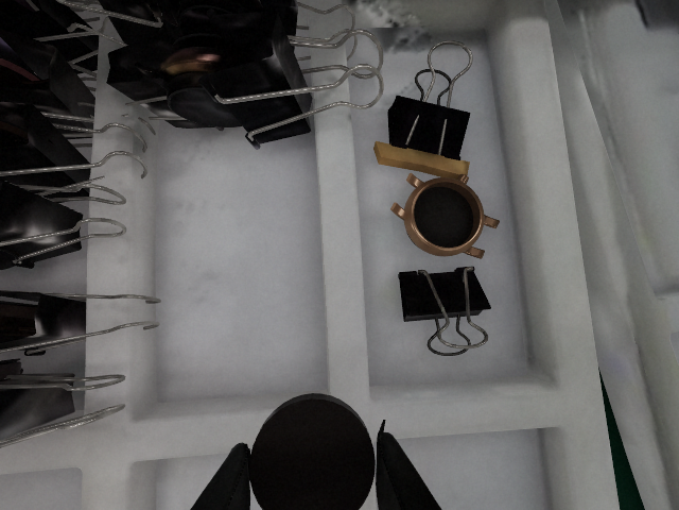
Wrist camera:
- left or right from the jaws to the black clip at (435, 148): right
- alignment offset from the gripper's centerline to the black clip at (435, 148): 6.6 cm to the right and 7.7 cm up
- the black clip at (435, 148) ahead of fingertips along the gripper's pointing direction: 11.8 cm
